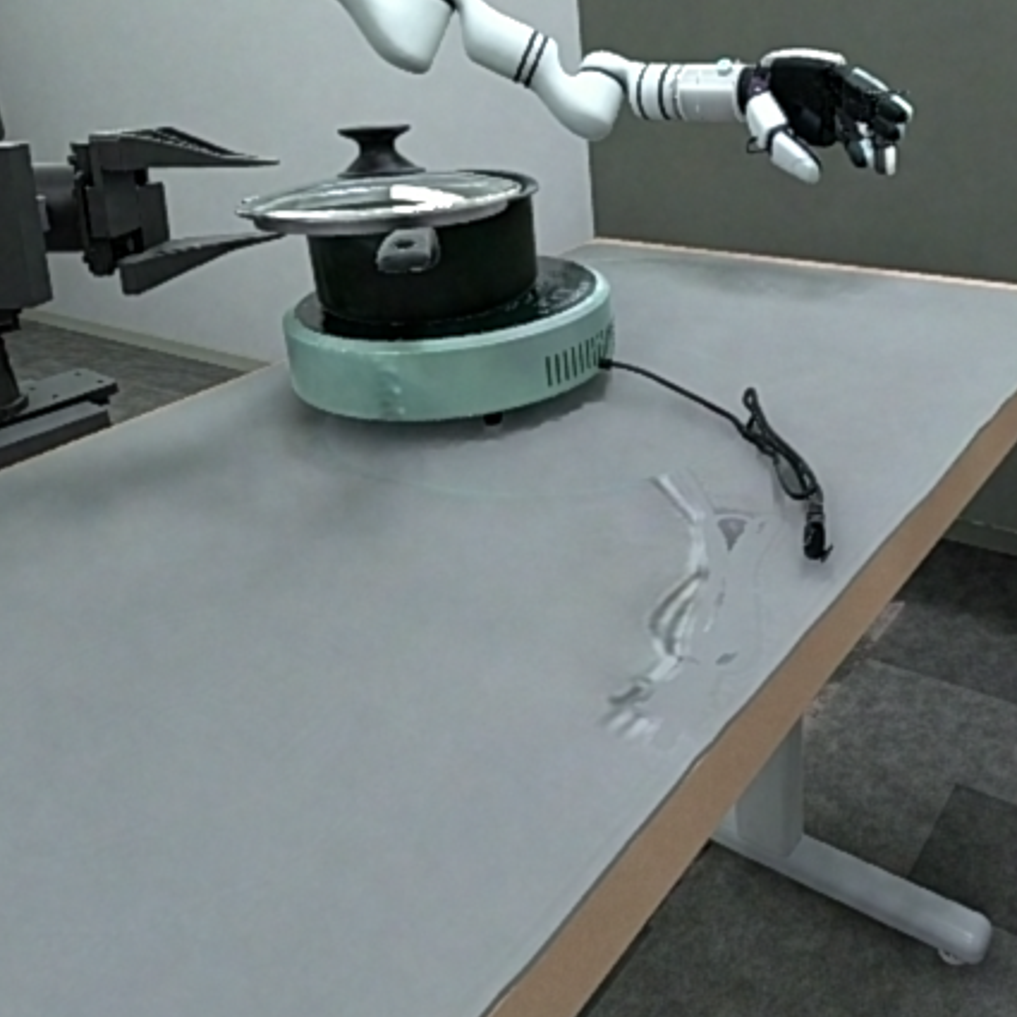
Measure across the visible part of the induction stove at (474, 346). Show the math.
Physical size ≈ 24.6 cm
Endpoints: (292, 374), (612, 326)
Size in pixels = sqrt((612 - 292)^2 + (374 - 326)^2) = 324 px
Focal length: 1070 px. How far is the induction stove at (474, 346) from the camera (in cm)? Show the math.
Distance = focal length * physical size / size in pixels = 1070 * 24.6 / 324 = 81.2 cm
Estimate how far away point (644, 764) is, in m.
0.454
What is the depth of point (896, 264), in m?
1.628
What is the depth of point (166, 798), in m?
0.452
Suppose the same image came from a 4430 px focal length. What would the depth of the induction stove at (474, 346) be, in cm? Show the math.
Distance = focal length * physical size / size in pixels = 4430 * 24.6 / 324 = 336.4 cm
